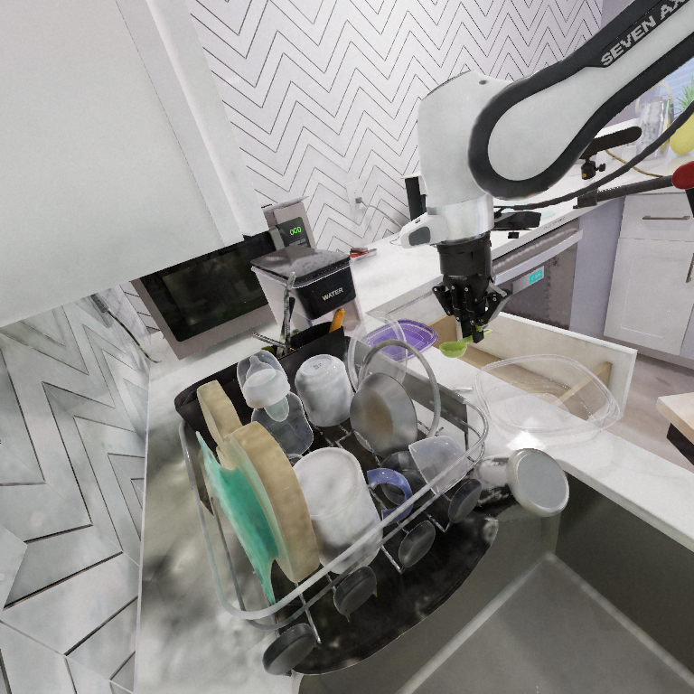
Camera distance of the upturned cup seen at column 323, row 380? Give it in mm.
476 mm from the camera.

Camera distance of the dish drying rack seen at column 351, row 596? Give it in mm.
250 mm from the camera.

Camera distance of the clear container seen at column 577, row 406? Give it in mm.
502 mm from the camera.

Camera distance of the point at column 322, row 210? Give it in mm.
1512 mm from the camera.

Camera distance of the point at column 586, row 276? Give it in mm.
1562 mm from the camera.

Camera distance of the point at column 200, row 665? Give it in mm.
347 mm from the camera.

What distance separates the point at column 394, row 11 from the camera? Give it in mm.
It's about 1374 mm away.

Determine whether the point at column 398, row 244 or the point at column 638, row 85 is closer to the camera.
It's the point at column 638, row 85.

